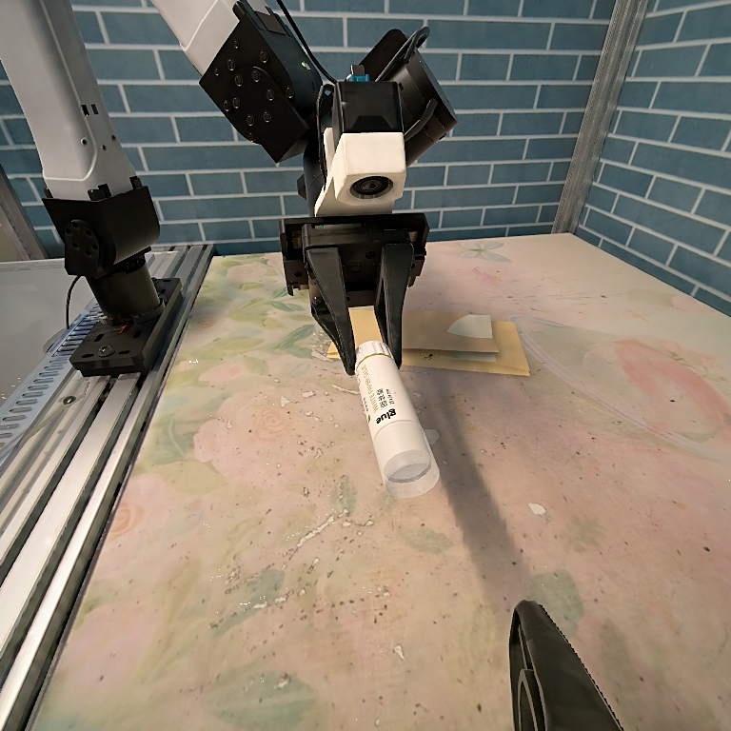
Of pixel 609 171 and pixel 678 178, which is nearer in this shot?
pixel 678 178

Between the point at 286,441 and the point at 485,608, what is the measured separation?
0.192m

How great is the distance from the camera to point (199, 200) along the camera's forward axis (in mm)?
679

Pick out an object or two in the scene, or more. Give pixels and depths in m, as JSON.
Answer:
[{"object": "white glue stick", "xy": [375, 374], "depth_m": 0.208}, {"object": "brown folded paper", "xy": [468, 333], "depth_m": 0.454}]

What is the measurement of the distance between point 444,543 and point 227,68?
0.358 meters

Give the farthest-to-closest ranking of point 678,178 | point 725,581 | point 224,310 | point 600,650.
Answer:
1. point 678,178
2. point 224,310
3. point 725,581
4. point 600,650

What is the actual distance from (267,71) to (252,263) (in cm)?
41.8

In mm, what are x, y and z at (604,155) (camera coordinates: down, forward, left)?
(-393, 712, -449)

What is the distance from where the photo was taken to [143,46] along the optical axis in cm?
55.0

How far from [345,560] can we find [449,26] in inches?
29.81

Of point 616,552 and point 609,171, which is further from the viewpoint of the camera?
point 609,171

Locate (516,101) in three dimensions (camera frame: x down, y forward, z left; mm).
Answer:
(-467, 672, -267)

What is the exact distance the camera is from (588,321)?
492 millimetres

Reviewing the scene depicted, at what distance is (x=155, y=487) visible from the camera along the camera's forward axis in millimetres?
293

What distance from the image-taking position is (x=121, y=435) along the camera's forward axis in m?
0.338

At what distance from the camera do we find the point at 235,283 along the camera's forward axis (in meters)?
0.590

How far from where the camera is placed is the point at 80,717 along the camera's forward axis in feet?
0.615

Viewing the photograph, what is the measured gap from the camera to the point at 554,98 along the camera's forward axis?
681 millimetres
